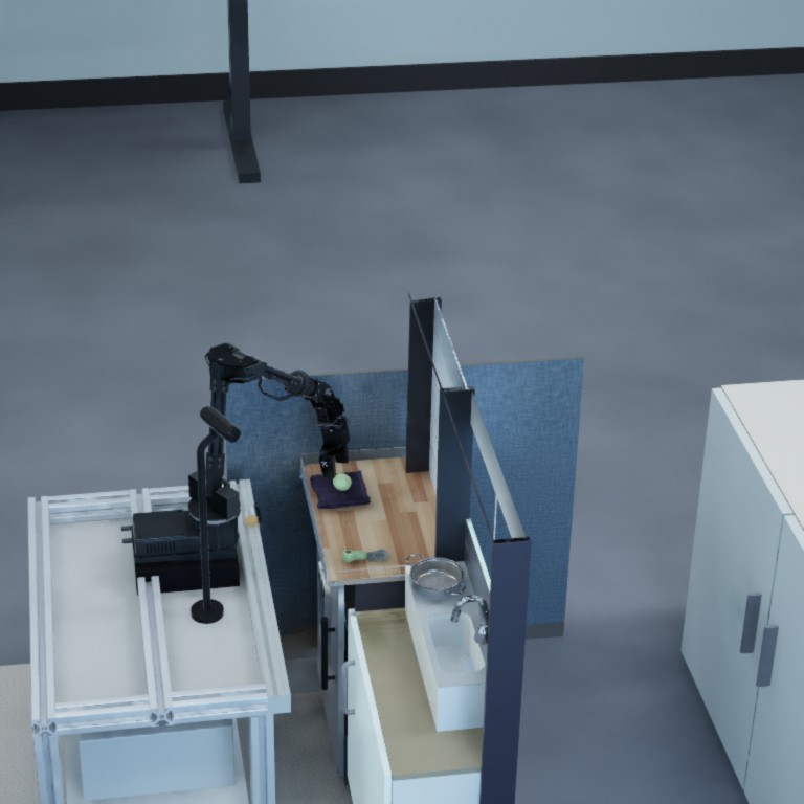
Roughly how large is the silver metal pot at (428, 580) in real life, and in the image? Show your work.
True size ~ 9.6 cm
Edges: (410, 576), (463, 576)
Size in pixels = 463 - 410 = 53 px
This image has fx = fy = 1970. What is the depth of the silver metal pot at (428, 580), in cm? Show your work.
Distance from the camera = focal length * true size / size in pixels = 1970 * 9.6 / 53 = 356.8 cm
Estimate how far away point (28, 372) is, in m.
5.216
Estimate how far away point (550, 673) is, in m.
4.196
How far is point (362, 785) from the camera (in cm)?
361.4
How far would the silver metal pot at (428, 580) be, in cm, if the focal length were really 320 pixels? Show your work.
Distance from the camera = focal length * true size / size in pixels = 320 * 9.6 / 53 = 58.0 cm
